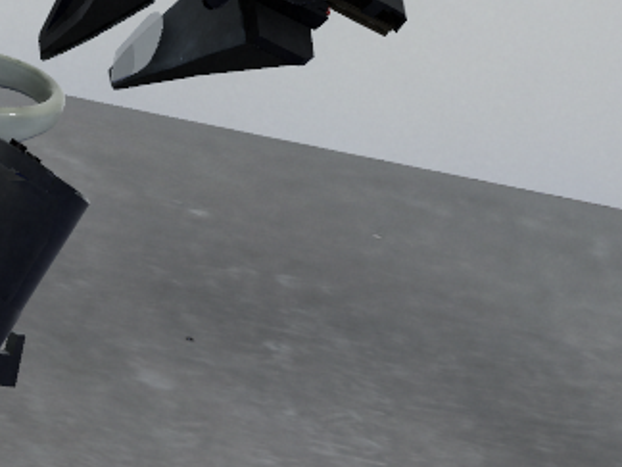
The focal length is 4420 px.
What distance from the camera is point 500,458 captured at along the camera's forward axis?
175.9 cm

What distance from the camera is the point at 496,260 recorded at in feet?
6.523

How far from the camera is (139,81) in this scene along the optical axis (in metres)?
1.640

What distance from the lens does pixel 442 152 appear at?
2092 mm

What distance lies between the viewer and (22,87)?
5.456 feet

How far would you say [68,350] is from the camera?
1741 mm

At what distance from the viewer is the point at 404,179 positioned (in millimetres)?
2062

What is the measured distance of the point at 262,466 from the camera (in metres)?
1.683

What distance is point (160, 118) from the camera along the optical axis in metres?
2.051
